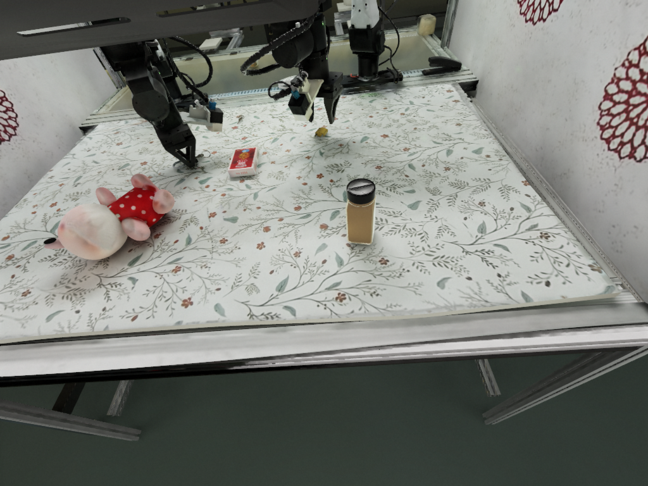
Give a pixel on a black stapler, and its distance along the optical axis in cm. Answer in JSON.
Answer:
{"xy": [436, 61], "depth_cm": 84.6}

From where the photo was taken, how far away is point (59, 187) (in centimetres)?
68.3

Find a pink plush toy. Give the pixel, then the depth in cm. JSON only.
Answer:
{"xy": [106, 219], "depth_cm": 48.5}

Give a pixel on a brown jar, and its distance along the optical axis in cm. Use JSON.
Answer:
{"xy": [359, 230], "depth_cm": 45.1}

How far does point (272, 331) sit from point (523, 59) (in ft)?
2.592

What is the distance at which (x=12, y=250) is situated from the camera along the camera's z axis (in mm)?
555

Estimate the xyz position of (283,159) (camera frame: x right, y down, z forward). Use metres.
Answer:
(-0.096, -0.198, 0.666)

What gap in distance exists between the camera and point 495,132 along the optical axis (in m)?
0.683

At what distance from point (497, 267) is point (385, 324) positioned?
0.193m

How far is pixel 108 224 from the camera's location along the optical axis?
0.485 m

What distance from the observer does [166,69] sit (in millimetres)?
791

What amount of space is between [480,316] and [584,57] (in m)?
0.491

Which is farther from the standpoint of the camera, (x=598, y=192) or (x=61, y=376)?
(x=598, y=192)

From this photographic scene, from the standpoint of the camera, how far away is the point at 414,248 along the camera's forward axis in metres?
0.462

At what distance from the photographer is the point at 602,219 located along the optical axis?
47.4cm

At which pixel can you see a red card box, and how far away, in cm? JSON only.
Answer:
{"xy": [245, 157], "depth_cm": 65.0}

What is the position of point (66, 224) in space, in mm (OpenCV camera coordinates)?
(-417, -30, 458)

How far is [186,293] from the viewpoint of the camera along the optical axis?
0.450m

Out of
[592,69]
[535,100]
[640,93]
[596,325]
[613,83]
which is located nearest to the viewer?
[596,325]

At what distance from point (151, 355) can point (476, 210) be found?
1.867 feet

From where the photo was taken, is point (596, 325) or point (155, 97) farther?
point (155, 97)
